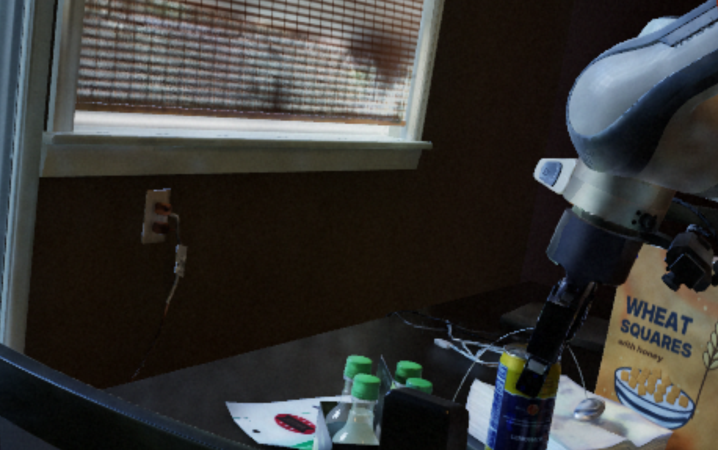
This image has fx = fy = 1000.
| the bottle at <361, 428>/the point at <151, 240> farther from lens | point at <151, 240> |
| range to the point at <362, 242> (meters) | 2.8 |
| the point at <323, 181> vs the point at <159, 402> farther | point at <323, 181> |
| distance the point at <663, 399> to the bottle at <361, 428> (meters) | 0.5 |
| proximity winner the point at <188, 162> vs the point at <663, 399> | point at <663, 399> |
